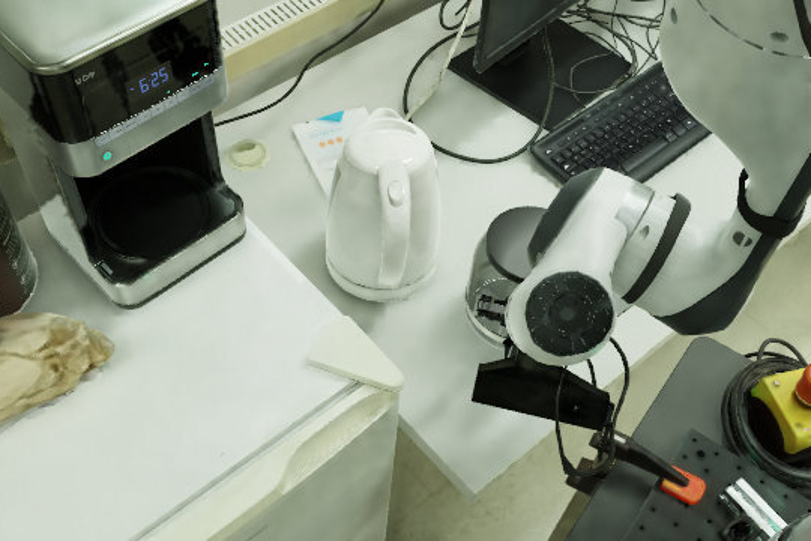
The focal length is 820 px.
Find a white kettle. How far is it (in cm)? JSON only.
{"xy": [394, 205], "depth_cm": 97.4}
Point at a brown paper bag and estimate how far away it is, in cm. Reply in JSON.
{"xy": [21, 355], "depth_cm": 88.3}
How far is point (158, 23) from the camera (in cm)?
76.0
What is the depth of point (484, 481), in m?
0.999
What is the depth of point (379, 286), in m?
1.126
